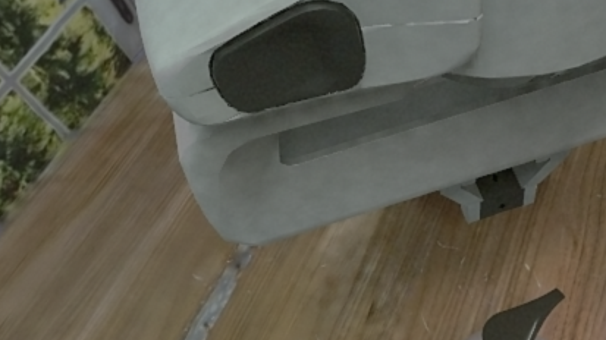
The distance from the camera to the spot at (432,144) is 177 millimetres.
The depth of the spot at (187,128) is 149 millimetres.
In camera coordinates, the spot at (542,82) has a depth of 167 millimetres.
The segment joining the spot at (204,201) and the spot at (432,144) has a length of 68 millimetres.
Of the spot at (59,197) and the spot at (528,261), the lower depth value goes to the spot at (528,261).
From the lens, the spot at (358,238) is about 529 millimetres away.
